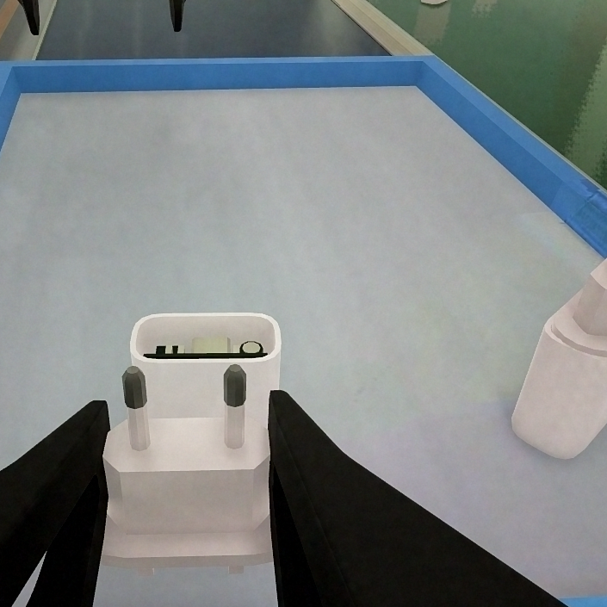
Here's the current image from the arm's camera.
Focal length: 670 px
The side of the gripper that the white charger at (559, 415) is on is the right.
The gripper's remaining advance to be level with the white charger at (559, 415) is 7.6cm.
